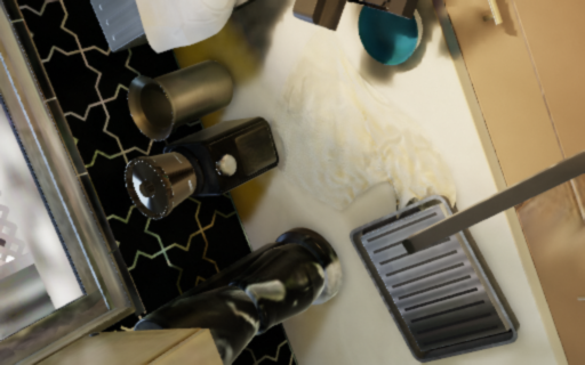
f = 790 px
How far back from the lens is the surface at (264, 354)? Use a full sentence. The range from the camera to the surface at (264, 354) is 1.75 m.
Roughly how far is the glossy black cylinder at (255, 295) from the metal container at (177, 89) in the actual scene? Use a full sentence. The real-world distance between the glossy black cylinder at (255, 295) and the metal container at (177, 89) is approximately 0.42 m.
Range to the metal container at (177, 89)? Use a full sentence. Relative to the camera, the metal container at (177, 89) sits at a depth of 1.53 m.
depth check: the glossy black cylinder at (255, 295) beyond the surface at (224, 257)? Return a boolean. False
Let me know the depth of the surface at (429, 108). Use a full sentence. The surface at (429, 108) has a depth from the camera of 1.34 m.
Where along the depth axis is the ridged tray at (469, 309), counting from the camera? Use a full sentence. From where the picture was taken, the ridged tray at (469, 309) is about 1.41 m away.
